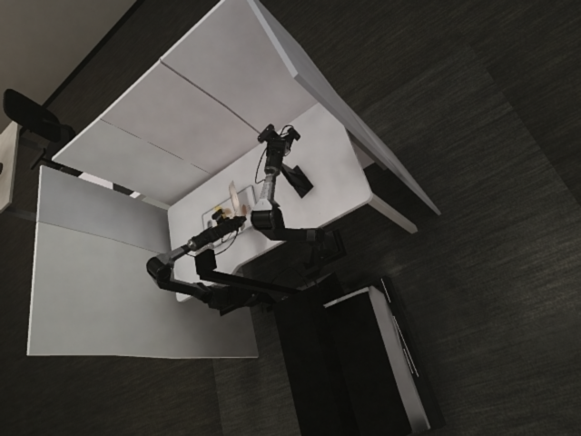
Along the viewing direction, how far away is the black stand at (300, 185) in m? Answer in a sentence.
Answer: That's 1.75 meters.
Find the distance between the spot at pixel (181, 203) and the camera. Measure in m. Answer in a sentence.
Answer: It's roughly 2.32 meters from the lens.
Camera distance of the spot at pixel (199, 231) in m? Answer in a sentence.
Answer: I'd estimate 2.16 meters.
Which one's nearer, the spot at pixel (185, 223) or the spot at pixel (183, 288)? Answer in a sentence.
Answer: The spot at pixel (183, 288) is nearer.
Would you say the spot at pixel (398, 221) or the spot at pixel (333, 159) is farther from the camera? Answer in a sentence.
Answer: The spot at pixel (398, 221) sits farther back.
